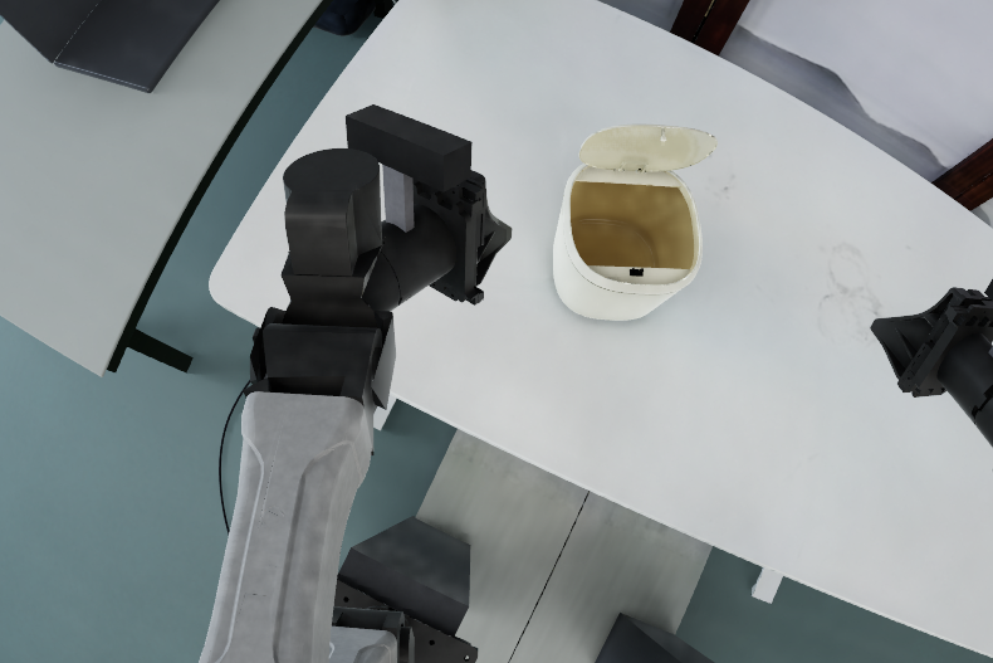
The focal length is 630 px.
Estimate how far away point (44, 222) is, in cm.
63.7
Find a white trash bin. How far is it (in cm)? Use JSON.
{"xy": [630, 200], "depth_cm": 67.6}
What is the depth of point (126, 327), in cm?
63.5
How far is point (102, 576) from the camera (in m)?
1.214
